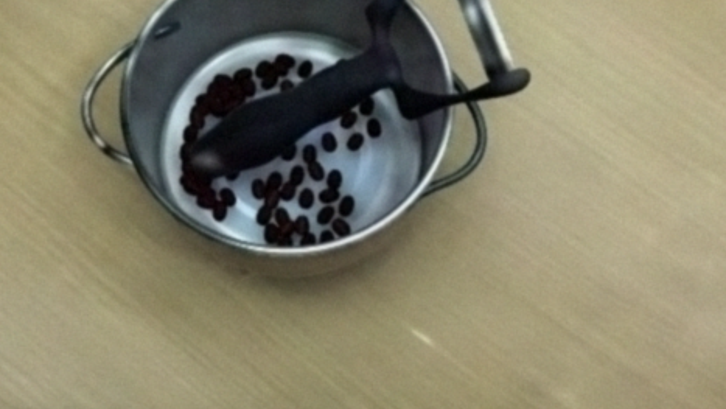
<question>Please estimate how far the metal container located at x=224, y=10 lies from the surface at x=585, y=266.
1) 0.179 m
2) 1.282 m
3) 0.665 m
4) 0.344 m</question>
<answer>1</answer>
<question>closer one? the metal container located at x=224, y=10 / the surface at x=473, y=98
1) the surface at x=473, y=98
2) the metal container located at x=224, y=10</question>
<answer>1</answer>
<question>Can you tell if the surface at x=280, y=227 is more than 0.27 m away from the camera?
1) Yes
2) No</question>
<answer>1</answer>
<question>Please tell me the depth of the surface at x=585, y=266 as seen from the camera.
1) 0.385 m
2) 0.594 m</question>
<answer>1</answer>
